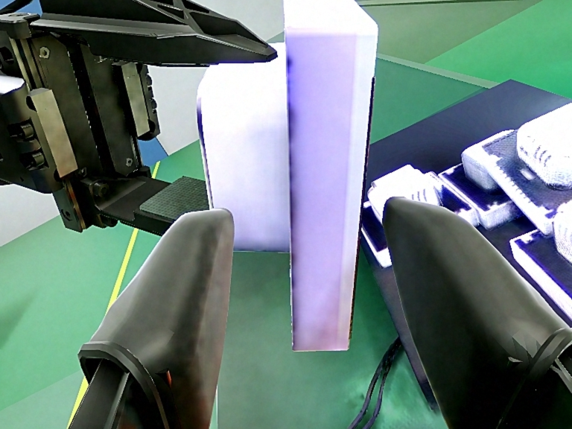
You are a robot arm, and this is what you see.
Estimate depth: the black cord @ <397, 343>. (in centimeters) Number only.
32.1
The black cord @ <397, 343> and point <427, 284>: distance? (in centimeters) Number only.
26.7
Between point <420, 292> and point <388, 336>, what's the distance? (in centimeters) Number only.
27.5
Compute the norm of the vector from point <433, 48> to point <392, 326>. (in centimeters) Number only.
74.9
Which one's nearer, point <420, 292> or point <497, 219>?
point <420, 292>
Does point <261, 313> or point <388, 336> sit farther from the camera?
point <261, 313>
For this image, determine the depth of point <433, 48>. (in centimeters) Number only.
90.3
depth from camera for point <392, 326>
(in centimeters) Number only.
34.2
